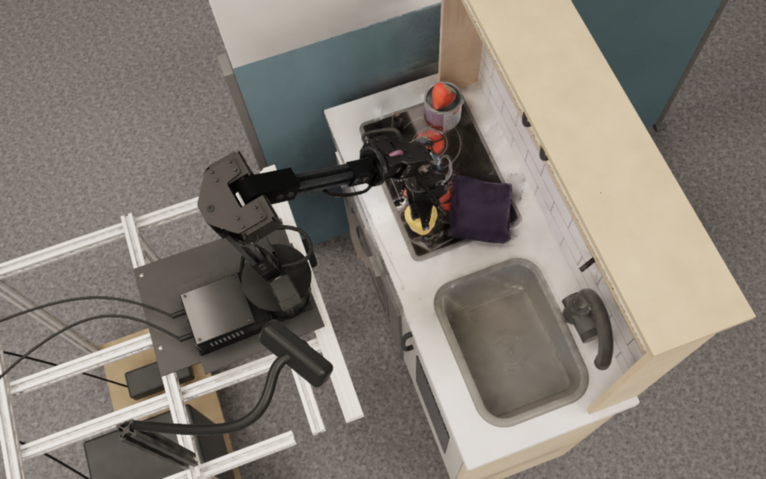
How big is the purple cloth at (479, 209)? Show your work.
True size: about 9.8 cm
Endpoints: (450, 205), (510, 214)
Apparent size = sqrt((510 - 450)^2 + (214 - 205)^2) = 61 px
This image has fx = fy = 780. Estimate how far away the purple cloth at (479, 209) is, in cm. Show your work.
Depth = focal length * true size / apparent size = 780 * 9.8 / 61 = 125.3 cm
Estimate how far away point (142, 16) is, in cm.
226.0
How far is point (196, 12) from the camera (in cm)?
225.8
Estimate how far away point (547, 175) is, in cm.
119.7
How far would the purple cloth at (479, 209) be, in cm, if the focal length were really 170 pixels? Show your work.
Depth = focal length * true size / apparent size = 170 * 9.8 / 61 = 27.3 cm
